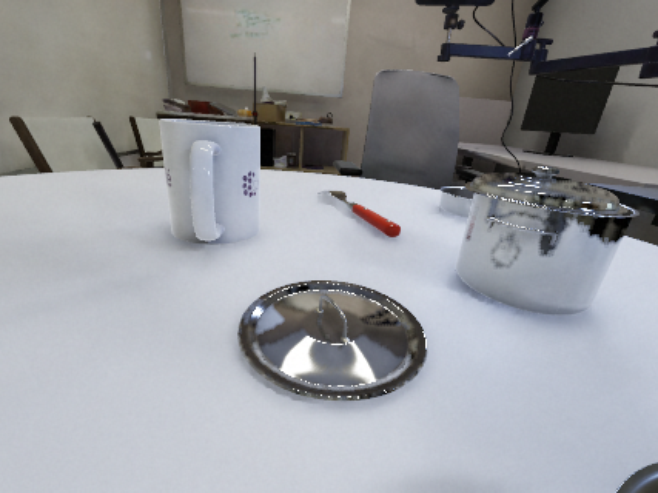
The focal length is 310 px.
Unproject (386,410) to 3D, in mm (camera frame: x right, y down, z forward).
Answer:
(23, 66, 127)

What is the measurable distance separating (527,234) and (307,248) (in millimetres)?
164

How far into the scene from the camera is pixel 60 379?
0.416 ft

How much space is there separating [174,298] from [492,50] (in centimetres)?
89.6

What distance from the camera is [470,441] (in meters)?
0.117

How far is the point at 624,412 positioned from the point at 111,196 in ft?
1.587

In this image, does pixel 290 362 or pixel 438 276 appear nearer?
pixel 290 362

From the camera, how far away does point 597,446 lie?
120mm

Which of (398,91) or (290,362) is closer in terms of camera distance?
(290,362)

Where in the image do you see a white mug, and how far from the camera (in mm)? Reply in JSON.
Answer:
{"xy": [196, 179], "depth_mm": 211}

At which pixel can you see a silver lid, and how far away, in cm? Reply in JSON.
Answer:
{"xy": [308, 358], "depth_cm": 14.8}

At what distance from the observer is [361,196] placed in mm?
492

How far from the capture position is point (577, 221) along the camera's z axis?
0.585 feet

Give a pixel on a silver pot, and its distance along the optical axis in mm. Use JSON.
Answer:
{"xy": [495, 241], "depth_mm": 206}

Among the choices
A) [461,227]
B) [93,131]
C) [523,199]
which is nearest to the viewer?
[523,199]

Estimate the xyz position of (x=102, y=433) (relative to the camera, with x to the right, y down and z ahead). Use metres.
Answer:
(-0.079, 0.065, 0.108)

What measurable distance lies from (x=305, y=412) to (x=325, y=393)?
0.034ft

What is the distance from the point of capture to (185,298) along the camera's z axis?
0.622ft

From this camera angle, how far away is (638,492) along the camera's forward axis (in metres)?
0.068

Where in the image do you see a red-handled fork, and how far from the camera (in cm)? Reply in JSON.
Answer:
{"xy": [378, 224], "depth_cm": 33.1}

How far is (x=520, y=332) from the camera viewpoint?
18.6 centimetres
